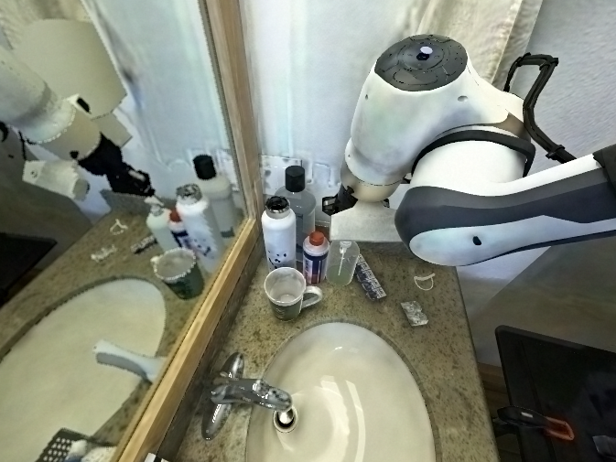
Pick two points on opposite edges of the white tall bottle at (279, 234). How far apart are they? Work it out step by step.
Actual size ≈ 6.8 cm
Opposite edges: (263, 234), (295, 234)
Size in the image = 295 − 263 = 32 px
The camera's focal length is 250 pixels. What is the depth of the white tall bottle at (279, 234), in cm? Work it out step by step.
Distance from the camera = focal length × actual size ÷ size in the image = 250 × 6.8 ÷ 32 = 53.1 cm
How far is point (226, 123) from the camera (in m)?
0.445
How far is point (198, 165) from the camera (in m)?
0.384
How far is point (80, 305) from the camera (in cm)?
23.8
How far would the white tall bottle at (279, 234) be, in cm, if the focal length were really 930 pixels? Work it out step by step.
Distance from the camera = focal length × actual size ÷ size in the image = 930 × 6.8 ÷ 32 = 197.6 cm
